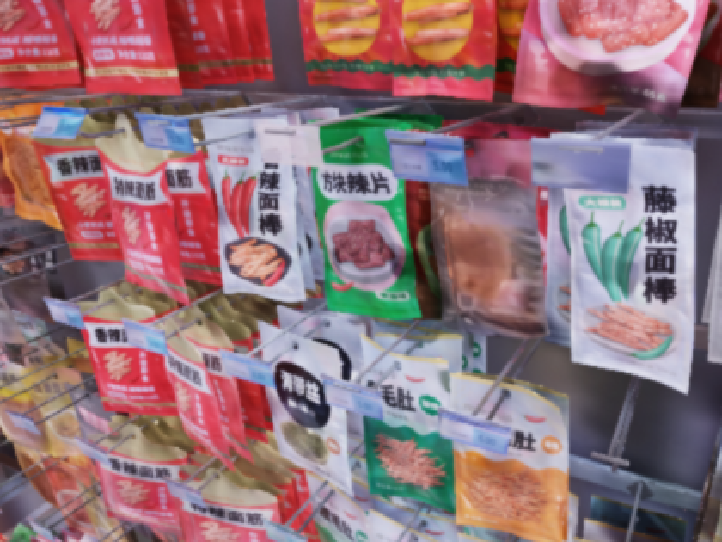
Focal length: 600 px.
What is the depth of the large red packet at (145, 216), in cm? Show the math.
True span ≈ 26.9 cm
Edges: (123, 113), (162, 292)
Span in pixels = √((162 − 123)² + (292 − 113)²) = 183 px
Depth = focal length × true span / span in pixels = 600 × 26.9 / 183 = 88.2 cm
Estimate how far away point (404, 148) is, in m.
0.567
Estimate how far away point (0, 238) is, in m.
1.399
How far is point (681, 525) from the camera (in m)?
0.924
